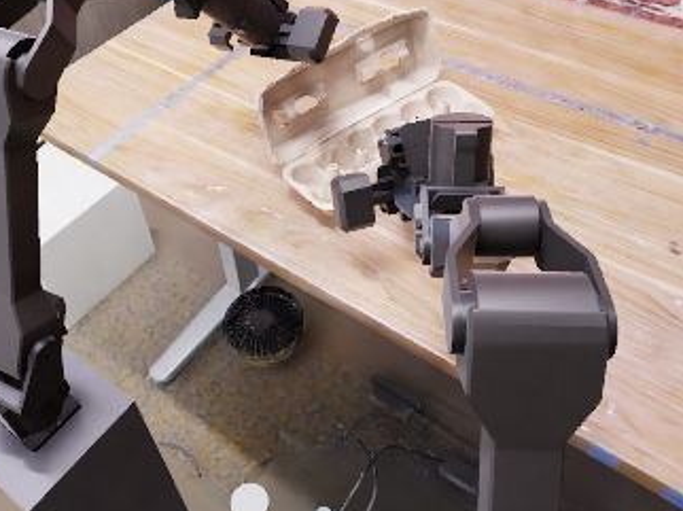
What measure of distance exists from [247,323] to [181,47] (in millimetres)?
786

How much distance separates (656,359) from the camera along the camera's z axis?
742mm

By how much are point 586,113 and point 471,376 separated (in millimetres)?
731

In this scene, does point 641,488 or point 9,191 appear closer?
point 9,191

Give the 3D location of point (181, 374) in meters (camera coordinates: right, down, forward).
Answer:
(-0.404, 0.298, 1.724)

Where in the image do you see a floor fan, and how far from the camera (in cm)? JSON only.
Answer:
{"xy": [255, 331], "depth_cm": 170.4}

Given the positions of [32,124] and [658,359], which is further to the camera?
[658,359]

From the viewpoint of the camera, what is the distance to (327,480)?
1555 mm

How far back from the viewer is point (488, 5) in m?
1.185

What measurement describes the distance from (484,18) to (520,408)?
3.051ft

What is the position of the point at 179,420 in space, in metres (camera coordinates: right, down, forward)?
(-0.389, 0.394, 1.645)

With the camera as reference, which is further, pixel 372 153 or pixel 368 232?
pixel 372 153

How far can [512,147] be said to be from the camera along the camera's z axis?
3.124 feet

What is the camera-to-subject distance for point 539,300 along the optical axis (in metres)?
0.365

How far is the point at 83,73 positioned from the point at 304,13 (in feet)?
1.648

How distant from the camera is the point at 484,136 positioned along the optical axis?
64.0cm

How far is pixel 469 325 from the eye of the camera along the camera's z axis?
1.193 feet

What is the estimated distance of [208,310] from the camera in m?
1.808
